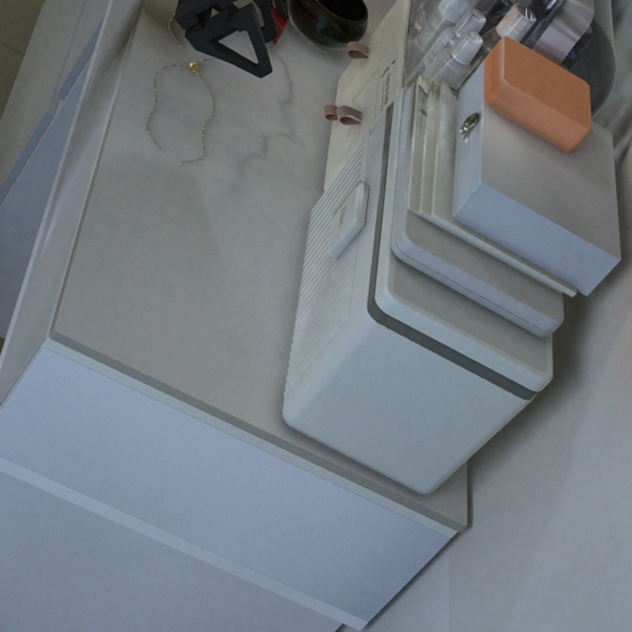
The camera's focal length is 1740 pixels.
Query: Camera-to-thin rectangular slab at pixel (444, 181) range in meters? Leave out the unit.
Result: 1.48
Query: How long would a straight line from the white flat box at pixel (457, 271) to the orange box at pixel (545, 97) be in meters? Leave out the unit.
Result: 0.20
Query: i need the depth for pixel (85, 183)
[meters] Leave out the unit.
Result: 1.63
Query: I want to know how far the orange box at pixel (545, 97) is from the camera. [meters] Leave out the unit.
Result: 1.52
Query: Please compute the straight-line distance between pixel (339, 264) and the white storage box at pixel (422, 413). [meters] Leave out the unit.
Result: 0.16
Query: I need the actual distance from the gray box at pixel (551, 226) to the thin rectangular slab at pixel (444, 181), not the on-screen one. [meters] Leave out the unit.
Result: 0.10
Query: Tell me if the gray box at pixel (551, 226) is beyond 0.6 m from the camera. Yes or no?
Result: Yes.
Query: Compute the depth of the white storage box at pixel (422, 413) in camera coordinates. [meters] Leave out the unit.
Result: 1.45
